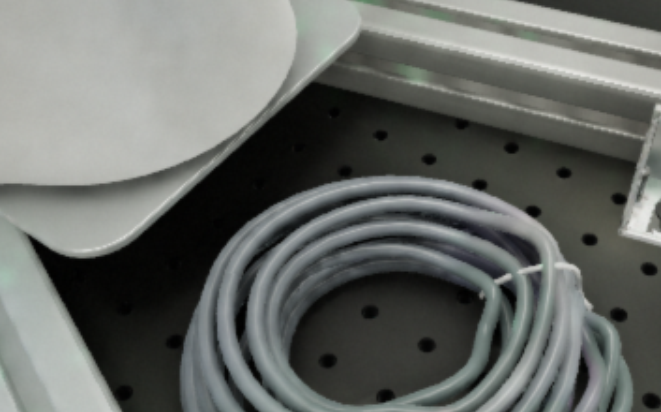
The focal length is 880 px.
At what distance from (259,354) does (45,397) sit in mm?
67

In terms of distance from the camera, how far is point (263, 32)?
1.064 ft

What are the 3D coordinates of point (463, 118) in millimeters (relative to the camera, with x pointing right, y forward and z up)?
(58, 384, 38)

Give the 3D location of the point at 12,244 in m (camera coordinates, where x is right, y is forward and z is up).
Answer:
(-0.106, 0.307, -0.013)

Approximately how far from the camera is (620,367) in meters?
0.290

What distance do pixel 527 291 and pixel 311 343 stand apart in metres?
0.080

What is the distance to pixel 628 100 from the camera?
0.338 meters

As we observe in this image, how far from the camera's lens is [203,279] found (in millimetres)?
342

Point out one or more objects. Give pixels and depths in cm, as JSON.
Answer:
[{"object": "grey cable", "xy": [459, 236], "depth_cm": 31.4}]

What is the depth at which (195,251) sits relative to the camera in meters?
0.351

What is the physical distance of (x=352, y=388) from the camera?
0.306 meters

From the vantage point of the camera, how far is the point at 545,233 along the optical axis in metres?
0.302

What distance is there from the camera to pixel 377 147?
381 millimetres
